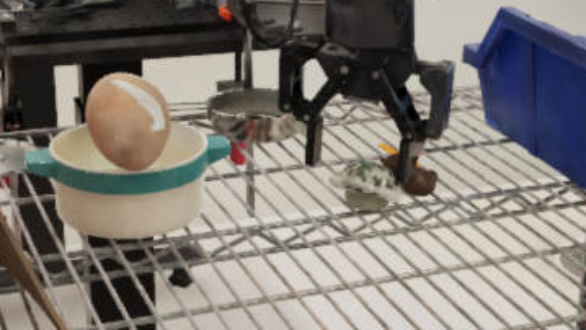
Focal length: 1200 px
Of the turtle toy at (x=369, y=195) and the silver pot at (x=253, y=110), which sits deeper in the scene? In terms of distance to the camera, between the turtle toy at (x=369, y=195) and the silver pot at (x=253, y=110) the larger belongs to the silver pot.
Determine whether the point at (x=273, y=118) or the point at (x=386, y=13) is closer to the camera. Of the two, the point at (x=273, y=118) and the point at (x=386, y=13), the one nearest the camera is the point at (x=386, y=13).
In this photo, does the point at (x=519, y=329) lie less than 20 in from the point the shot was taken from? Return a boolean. False
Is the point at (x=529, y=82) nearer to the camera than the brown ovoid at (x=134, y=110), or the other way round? Looking at the brown ovoid at (x=134, y=110) and the point at (x=529, y=82), the camera sits closer to the brown ovoid at (x=134, y=110).
